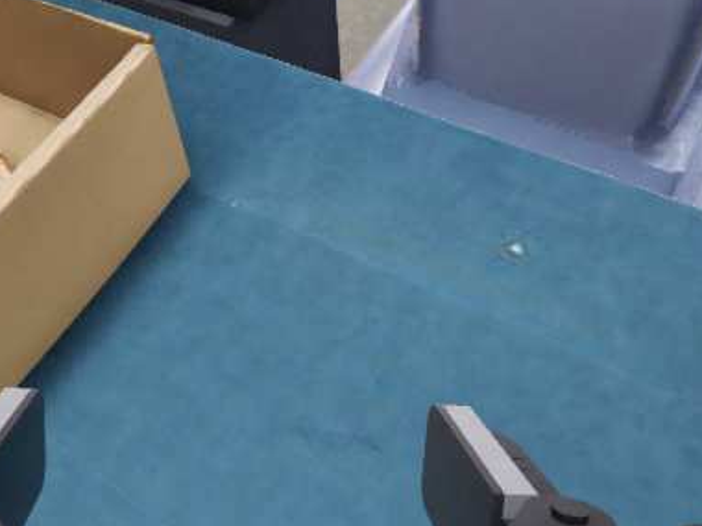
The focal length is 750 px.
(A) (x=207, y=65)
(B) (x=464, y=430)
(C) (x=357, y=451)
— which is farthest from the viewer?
(A) (x=207, y=65)

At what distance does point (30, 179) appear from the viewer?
31.0 cm

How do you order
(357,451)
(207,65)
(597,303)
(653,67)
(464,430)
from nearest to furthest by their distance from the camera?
(464,430)
(357,451)
(597,303)
(207,65)
(653,67)

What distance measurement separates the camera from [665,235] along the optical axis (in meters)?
0.404

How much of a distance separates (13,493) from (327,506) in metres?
0.223

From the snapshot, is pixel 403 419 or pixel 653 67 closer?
pixel 403 419

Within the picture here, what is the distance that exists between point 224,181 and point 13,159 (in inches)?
5.62

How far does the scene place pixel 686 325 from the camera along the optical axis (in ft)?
1.231

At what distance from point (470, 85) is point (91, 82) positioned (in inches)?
13.22

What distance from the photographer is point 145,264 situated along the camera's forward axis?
1.332 ft

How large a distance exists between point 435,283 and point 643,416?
0.109 metres

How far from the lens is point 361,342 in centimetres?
37.5

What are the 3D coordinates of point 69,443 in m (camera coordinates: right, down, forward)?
(-0.137, 0.089, 0.347)

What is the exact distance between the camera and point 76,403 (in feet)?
1.178

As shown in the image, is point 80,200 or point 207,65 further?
point 207,65

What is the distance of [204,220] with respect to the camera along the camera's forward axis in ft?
1.385

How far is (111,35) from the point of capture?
1.227 feet

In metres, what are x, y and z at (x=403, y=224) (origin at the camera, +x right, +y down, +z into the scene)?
(0.027, -0.021, 0.415)

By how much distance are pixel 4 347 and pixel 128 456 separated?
81mm

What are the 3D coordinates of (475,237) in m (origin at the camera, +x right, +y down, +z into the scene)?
(0.063, -0.013, 0.408)

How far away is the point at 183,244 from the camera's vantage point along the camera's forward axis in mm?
413

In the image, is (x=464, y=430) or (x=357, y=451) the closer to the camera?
(x=464, y=430)

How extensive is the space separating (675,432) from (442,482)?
0.783 feet
